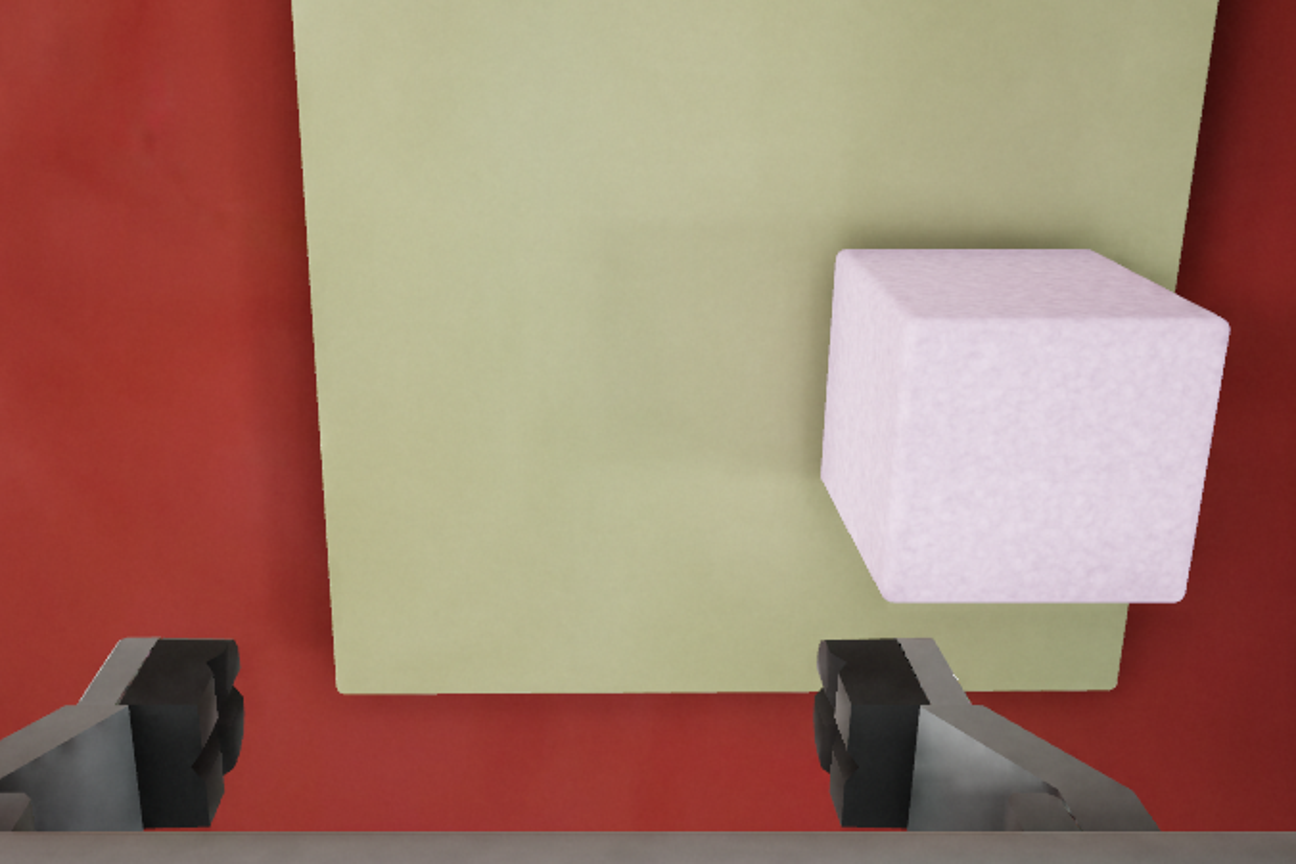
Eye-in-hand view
3D dist the pink block located at 988,456 to the beige slab located at 505,196	12cm
farther of the pink block and the beige slab	the beige slab
